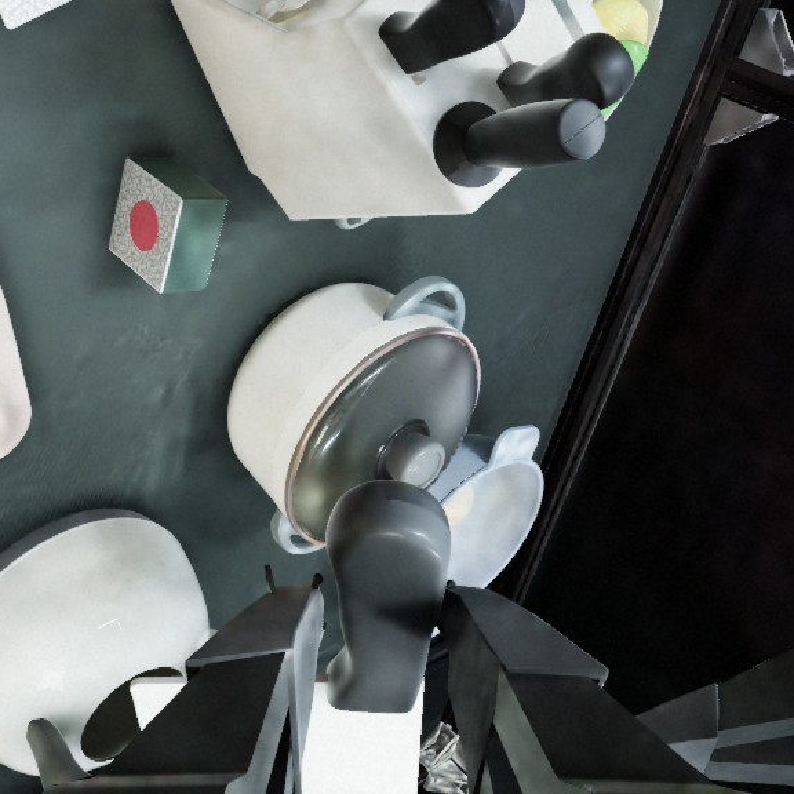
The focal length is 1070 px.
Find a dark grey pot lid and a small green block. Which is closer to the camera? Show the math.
Dark grey pot lid: at (397, 421), depth ≈ 47.1 cm
Small green block: at (168, 201), depth ≈ 37.3 cm
Depths: 37.3 < 47.1
Closer to the camera: small green block
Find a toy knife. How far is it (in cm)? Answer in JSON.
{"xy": [450, 24], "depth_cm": 25.6}
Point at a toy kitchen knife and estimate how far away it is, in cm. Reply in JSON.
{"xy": [587, 64], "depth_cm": 25.5}
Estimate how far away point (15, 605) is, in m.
0.435
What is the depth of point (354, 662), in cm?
17.1
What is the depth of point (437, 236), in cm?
54.0
